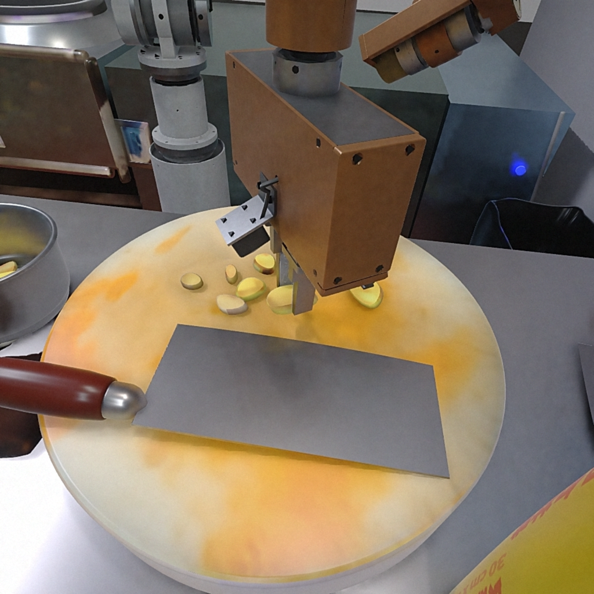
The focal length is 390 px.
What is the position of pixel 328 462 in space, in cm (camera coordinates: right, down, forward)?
(2.0, 10.8, 25.8)

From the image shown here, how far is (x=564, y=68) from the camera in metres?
1.451

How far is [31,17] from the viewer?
118.3 cm

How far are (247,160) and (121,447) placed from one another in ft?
0.689

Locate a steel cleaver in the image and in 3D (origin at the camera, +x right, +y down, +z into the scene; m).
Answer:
(210, 370), at (-0.063, 0.054, 0.291)

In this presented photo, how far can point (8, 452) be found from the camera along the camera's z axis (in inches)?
12.65

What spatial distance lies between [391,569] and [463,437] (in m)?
0.109

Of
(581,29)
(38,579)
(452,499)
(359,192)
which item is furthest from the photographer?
(581,29)

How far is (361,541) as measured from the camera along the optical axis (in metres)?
0.227

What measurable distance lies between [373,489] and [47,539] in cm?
24.0

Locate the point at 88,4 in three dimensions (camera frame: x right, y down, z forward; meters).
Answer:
(-0.673, -0.942, 1.273)

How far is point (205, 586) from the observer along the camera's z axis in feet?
0.778

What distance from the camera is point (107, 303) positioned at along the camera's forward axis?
349mm

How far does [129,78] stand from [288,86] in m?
1.198

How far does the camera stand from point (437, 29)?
1.304 feet

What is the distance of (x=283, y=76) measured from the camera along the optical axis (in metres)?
0.198

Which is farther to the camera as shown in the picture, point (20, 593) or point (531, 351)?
point (531, 351)

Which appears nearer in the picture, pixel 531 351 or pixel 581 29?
pixel 531 351
